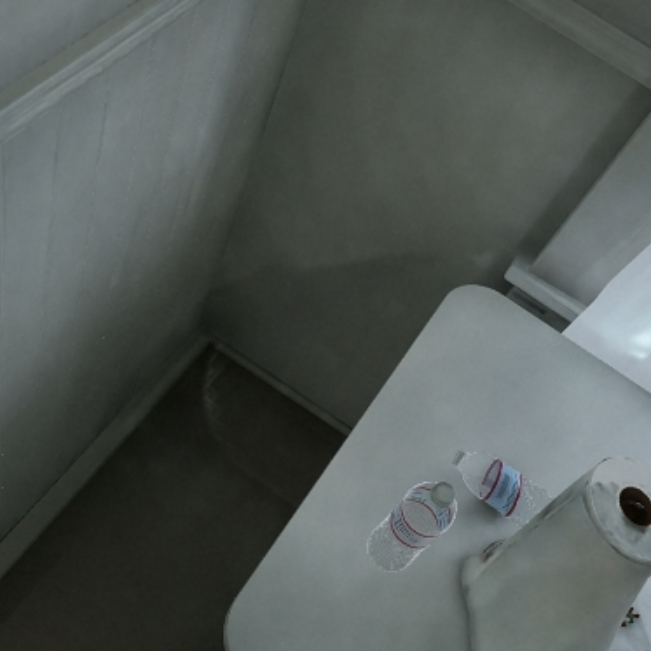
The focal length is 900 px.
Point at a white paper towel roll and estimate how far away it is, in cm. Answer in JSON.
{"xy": [541, 637], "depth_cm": 105.1}
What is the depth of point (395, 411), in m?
1.330
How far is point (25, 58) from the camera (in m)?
0.852
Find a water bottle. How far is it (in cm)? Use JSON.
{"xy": [400, 543], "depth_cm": 110.8}
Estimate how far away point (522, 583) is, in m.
1.088
